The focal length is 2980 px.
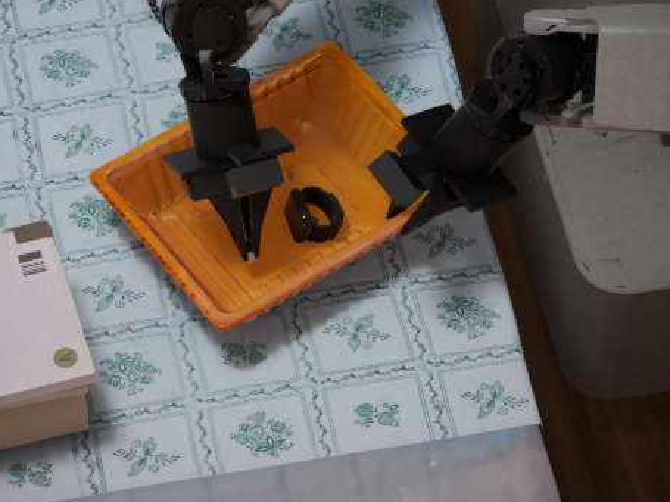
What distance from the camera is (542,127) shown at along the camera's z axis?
3.024m

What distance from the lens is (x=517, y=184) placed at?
314.7 cm

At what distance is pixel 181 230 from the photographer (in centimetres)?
266.5

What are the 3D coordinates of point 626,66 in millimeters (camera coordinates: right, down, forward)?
(239, -151, 2441)

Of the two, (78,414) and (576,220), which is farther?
(576,220)

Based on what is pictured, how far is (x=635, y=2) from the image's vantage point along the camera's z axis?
2968mm

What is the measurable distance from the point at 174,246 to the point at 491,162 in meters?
0.315

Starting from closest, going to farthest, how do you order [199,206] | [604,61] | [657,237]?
[604,61] → [199,206] → [657,237]

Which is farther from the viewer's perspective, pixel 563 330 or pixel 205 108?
pixel 563 330

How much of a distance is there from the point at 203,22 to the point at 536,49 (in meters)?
0.284

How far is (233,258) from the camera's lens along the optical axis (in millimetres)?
2647

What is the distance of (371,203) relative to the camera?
268.6cm

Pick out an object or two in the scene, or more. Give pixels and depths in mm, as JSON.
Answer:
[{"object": "book", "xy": [78, 389], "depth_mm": 2465}, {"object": "black smartwatch", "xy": [309, 230], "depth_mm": 2638}]

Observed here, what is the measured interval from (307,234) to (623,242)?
42.8cm

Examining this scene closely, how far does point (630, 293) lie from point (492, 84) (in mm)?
449

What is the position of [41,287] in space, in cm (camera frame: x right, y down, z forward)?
(-24.7, 3.1, 250.5)

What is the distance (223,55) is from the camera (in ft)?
8.288

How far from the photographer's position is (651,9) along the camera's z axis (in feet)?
8.159
